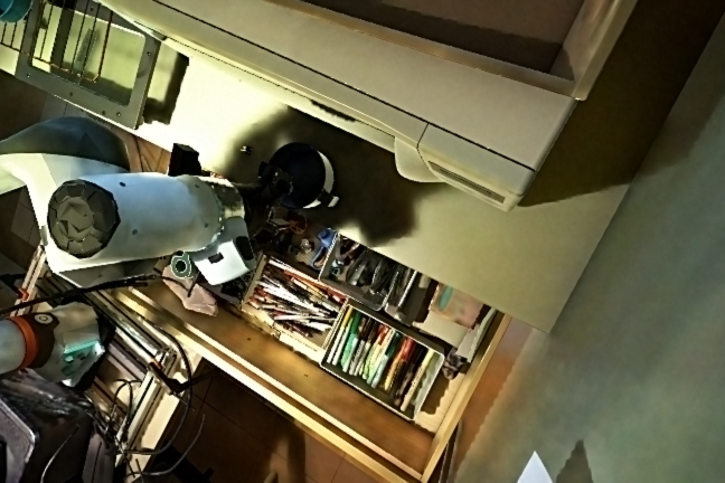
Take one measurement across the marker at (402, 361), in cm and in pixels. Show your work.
True span ~ 13.2 cm
Edge pixels: (390, 397), (411, 338)
Span in the image = sqrt((411 - 390)**2 + (397 - 338)**2) = 63 px
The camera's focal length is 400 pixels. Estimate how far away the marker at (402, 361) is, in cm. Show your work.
Depth = focal length * true span / span in the image = 400 * 13.2 / 63 = 83.8 cm
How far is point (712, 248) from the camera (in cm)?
26.6
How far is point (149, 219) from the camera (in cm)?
36.6
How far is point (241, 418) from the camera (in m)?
1.880
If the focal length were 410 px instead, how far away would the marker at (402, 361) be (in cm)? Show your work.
Depth = focal length * true span / span in the image = 410 * 13.2 / 63 = 85.9 cm
